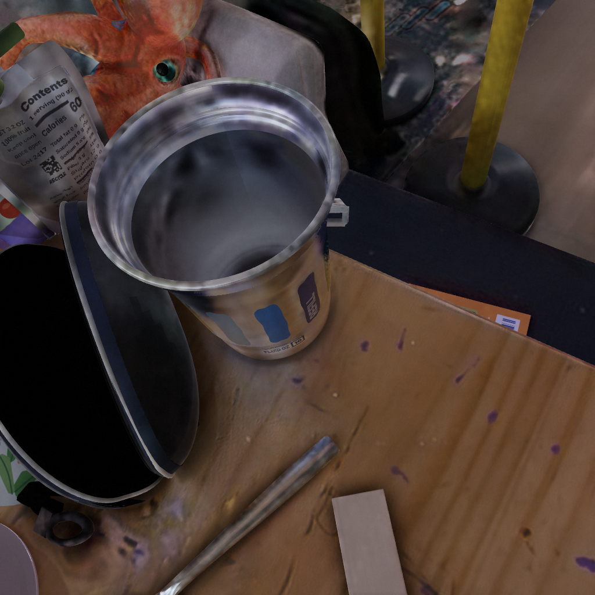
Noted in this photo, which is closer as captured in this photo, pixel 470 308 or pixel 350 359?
pixel 350 359

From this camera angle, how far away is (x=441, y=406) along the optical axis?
0.273 metres

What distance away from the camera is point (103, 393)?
0.300 metres

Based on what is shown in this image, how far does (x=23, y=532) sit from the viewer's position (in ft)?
0.910

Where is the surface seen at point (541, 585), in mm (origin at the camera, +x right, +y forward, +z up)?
(107, 234, -126)

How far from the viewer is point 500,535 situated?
0.245 meters

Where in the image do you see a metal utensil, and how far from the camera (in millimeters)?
[270,495], 259 millimeters

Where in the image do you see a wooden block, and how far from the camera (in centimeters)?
[379, 565], 23.3 centimeters

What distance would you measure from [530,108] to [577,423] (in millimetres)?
1475

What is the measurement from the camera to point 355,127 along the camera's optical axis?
1.352 metres

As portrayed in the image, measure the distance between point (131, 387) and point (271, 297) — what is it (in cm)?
7.2

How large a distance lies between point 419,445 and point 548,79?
62.91 inches

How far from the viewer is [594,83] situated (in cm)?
151.2

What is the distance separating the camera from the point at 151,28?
0.856 meters

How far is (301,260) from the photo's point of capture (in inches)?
8.09

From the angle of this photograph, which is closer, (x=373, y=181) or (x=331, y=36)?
(x=373, y=181)

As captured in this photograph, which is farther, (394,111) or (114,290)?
(394,111)

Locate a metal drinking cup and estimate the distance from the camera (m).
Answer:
(205, 151), 0.246 m

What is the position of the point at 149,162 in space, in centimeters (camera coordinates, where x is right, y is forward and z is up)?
(-6.4, 23.2, 5.8)

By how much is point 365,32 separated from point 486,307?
0.970 meters
